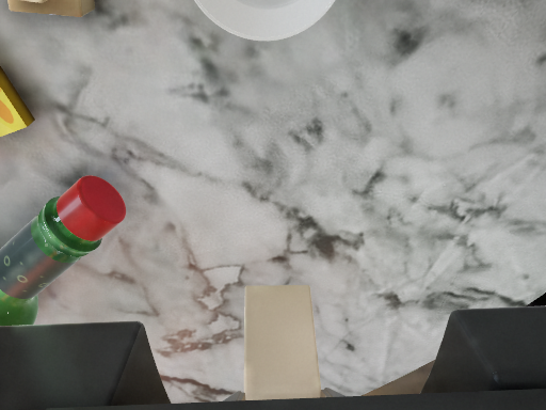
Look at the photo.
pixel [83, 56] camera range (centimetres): 19
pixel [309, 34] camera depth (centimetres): 19
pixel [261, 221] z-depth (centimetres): 23
